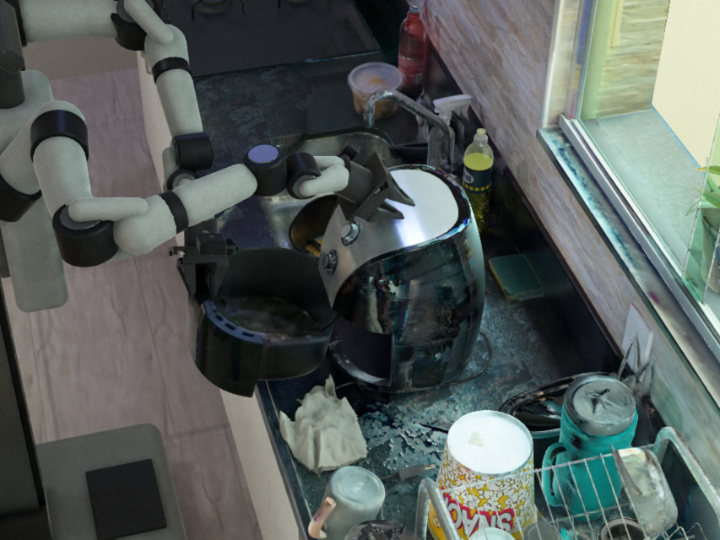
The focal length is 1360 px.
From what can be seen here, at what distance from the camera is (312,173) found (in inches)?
81.10

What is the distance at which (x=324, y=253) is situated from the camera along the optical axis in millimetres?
2289

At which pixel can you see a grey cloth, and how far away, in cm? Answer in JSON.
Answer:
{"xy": [316, 434], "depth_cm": 221.8}

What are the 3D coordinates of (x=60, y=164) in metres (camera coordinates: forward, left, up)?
(2.032, 0.446, 0.156)

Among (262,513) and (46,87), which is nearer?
(46,87)

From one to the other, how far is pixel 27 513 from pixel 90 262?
3.556ft

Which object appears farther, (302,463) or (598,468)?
(302,463)

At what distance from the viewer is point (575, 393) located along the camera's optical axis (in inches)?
79.10

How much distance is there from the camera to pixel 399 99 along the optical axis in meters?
2.576

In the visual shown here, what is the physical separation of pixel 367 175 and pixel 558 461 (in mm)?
528

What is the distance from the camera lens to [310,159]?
2.081 m

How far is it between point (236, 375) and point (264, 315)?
196 mm

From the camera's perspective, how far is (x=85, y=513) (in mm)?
2967

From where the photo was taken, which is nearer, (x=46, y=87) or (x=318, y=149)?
(x=46, y=87)

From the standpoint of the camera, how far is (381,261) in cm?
213.8

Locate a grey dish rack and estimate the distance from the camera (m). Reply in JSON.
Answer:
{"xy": [437, 500], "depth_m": 1.841}

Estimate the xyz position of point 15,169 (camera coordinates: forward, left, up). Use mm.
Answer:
(2153, 542, 159)

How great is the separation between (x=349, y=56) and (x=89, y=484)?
112.9cm

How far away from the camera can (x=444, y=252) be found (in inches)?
84.55
